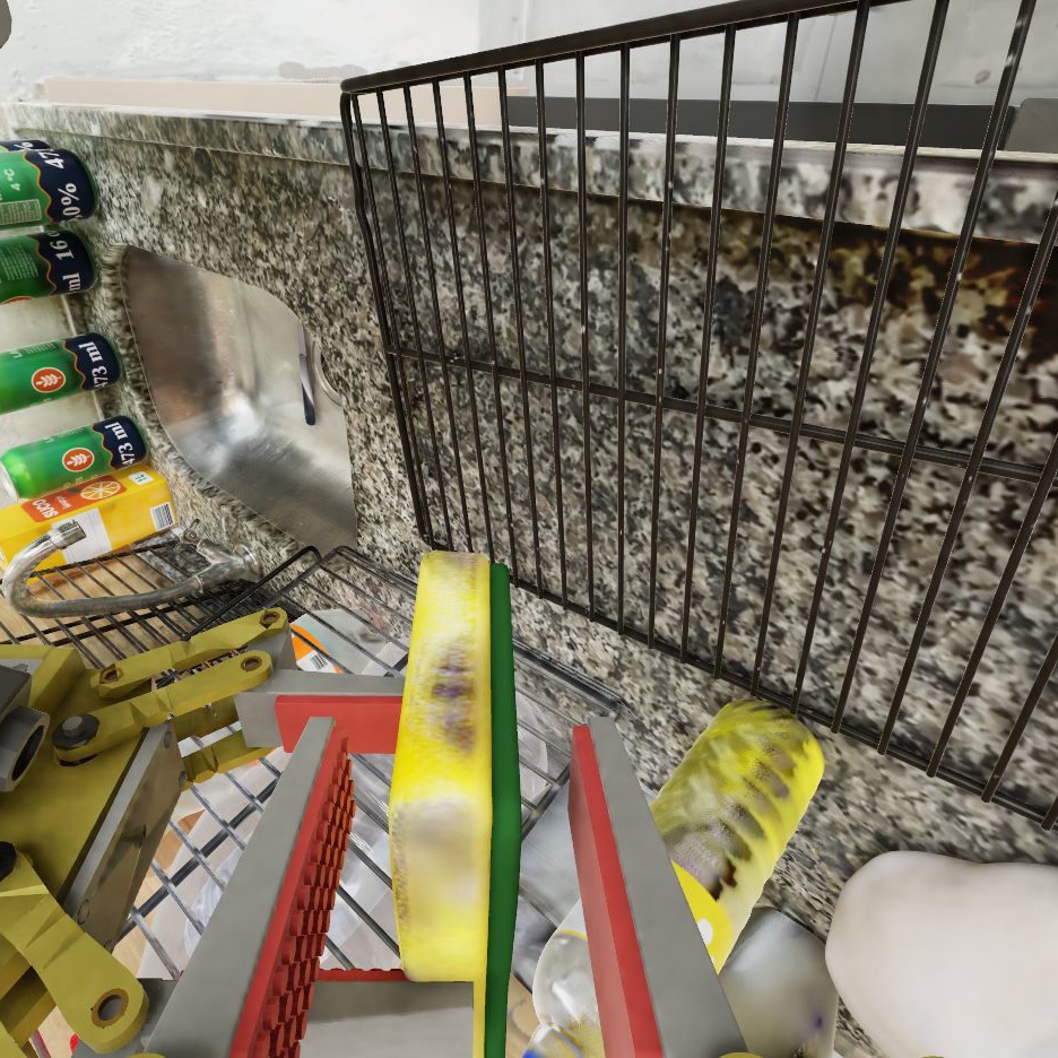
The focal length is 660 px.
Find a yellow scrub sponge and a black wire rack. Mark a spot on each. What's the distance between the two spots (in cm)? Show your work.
Yellow scrub sponge: at (469, 898), depth ≈ 10.7 cm
Black wire rack: at (774, 6), depth ≈ 19.6 cm
Difference in the image plane ≈ 23.1 cm
Depth difference = 19.6 - 10.7 = 8.9 cm
Total distance = √(difference in the image plane² + depth difference²) = √(23.1² + 8.9²) = 24.8 cm
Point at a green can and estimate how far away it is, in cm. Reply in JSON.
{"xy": [5, 179], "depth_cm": 59.5}
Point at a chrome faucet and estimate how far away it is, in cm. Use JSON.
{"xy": [25, 605], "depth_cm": 57.5}
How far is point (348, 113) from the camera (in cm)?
35.9
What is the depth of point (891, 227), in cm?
21.6
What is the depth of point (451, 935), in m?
0.11
